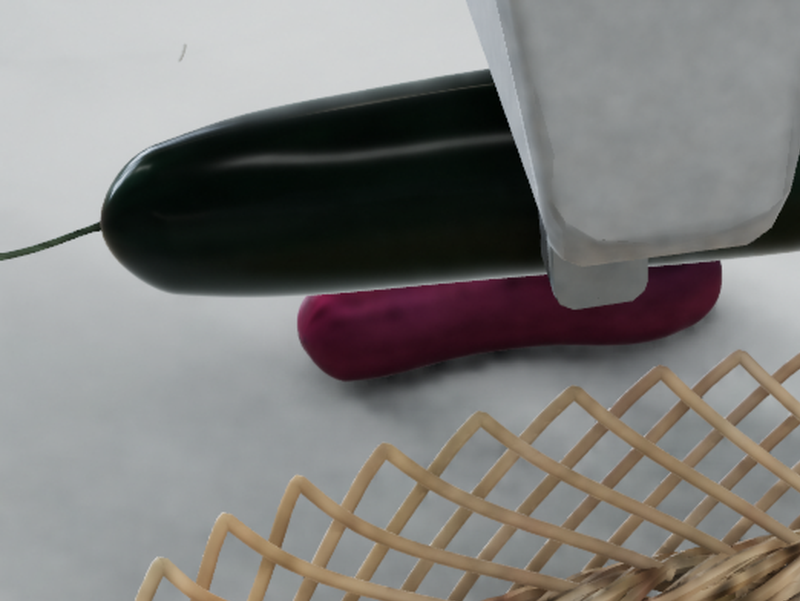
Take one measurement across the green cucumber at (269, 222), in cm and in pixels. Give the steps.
Actual size ≈ 3.5 cm
Opposite edges: (259, 110), (276, 297)
Size in the image = √((276 - 259)² + (297 - 110)²) = 188 px
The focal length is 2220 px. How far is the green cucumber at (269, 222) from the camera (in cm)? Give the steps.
Depth = focal length × actual size / size in the image = 2220 × 3.5 / 188 = 41.3 cm
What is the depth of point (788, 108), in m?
0.322
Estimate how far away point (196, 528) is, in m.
0.519
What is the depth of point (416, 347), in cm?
55.3
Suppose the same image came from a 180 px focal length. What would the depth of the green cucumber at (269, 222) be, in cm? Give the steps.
Depth = focal length × actual size / size in the image = 180 × 3.5 / 188 = 3.4 cm
